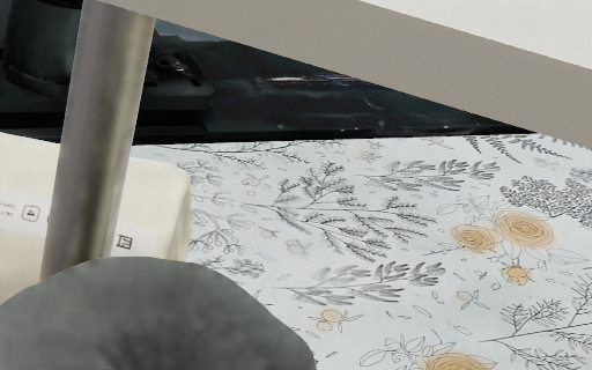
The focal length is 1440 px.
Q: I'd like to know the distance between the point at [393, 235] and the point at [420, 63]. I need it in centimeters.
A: about 60.0 cm
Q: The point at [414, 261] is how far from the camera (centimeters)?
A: about 84.6 cm
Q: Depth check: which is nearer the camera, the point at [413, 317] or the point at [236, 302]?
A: the point at [236, 302]
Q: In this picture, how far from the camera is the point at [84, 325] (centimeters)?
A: about 44.3 cm
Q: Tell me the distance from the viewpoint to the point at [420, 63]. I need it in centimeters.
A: about 26.9 cm
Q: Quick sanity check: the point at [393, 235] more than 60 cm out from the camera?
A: yes
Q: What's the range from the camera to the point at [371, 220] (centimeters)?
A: about 87.4 cm
